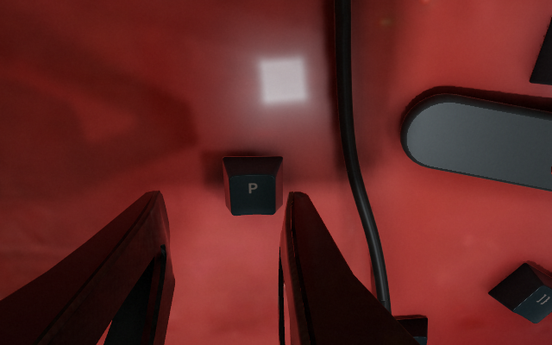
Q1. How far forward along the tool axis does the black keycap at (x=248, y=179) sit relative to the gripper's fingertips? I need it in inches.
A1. The black keycap at (x=248, y=179): 0.9 inches.

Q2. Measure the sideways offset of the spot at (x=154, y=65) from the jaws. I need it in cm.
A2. Close to 2.0 centimeters to the left.

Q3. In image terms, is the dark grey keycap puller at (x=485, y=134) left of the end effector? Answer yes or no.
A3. No.

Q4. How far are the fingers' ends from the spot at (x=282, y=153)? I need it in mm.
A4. 37 millimeters.

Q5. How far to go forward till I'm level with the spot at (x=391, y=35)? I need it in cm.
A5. Roughly 3.9 centimeters ahead of the tips.

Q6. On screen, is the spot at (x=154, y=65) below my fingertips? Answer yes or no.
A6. No.

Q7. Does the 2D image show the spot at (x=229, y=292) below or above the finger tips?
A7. In the 2D image, the spot at (x=229, y=292) is below the finger tips.

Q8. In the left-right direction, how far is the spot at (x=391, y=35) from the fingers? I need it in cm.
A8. Close to 4.2 centimeters to the right.

